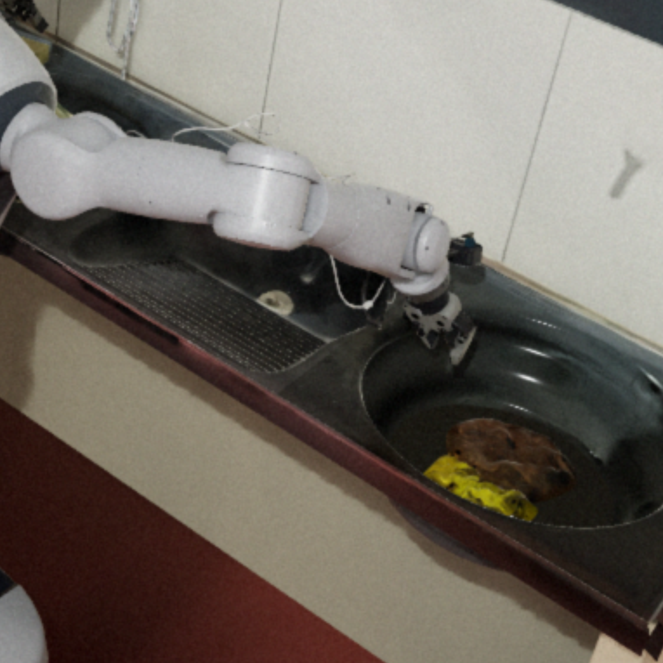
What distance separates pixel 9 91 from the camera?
180.8 centimetres

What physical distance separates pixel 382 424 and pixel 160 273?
0.432 m

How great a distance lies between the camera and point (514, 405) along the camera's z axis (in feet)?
7.702

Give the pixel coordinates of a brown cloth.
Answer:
[498,459]

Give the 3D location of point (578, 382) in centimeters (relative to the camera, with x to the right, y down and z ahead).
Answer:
(37.4, 7.6, 231.6)

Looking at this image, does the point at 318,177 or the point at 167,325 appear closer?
the point at 318,177

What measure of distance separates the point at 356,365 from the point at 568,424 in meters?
0.379

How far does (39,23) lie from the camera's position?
2.546m

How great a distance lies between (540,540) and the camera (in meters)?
1.928

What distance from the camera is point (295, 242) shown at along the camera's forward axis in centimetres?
169.2

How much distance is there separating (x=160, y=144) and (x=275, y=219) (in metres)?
0.184

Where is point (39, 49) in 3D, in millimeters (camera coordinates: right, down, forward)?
(-532, -513, 2662)

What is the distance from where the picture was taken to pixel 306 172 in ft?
5.518

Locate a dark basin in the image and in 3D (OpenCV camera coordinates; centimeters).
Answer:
(363, 387), at (4.6, 8.1, 220.9)

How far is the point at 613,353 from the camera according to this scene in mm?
2276

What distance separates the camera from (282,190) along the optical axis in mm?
1662

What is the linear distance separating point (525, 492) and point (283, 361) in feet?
1.284
